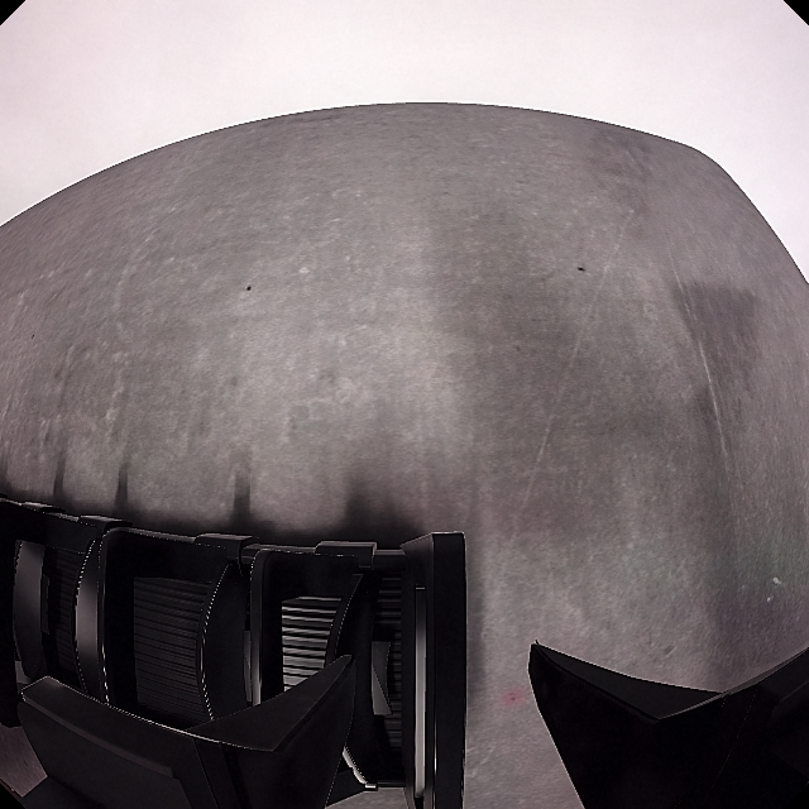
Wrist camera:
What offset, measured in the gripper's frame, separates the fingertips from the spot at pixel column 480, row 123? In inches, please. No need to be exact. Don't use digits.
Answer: Right three inches, up sixteen inches, forward seven inches.
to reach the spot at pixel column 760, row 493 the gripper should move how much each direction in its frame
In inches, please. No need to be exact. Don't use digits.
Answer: Right nine inches, up one inch, forward three inches.
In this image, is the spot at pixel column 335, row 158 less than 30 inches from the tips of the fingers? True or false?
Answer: True.
